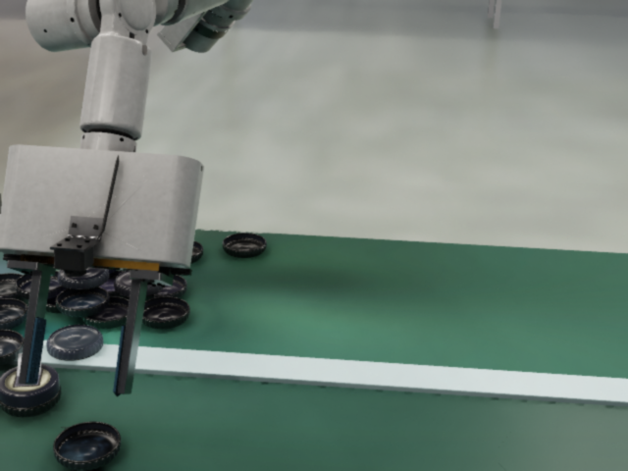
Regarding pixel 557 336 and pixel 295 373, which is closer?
pixel 295 373

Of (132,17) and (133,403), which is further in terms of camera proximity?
(133,403)

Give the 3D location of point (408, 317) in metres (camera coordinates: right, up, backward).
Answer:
(0.104, -0.090, -0.953)

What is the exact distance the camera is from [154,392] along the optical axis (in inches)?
32.22

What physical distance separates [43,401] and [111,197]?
8.40 inches

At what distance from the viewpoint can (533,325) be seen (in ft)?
3.096

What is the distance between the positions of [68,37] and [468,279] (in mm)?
536

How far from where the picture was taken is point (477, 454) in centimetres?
74.7

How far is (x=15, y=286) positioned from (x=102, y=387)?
0.200 meters

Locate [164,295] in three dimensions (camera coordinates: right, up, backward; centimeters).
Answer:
(-16.6, -6.7, -96.2)

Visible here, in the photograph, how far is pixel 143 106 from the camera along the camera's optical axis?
2.415 feet

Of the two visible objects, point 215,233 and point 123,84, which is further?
point 215,233

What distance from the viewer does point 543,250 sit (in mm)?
1118

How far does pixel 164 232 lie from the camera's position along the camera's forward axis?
2.268 ft

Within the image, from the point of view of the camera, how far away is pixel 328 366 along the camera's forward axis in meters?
0.857

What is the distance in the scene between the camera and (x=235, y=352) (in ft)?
2.882

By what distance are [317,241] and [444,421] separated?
1.279ft

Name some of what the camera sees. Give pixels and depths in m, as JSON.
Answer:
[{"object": "round black cover", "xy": [79, 440], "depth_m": 0.748}, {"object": "dark round cover", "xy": [83, 337], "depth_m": 0.876}]
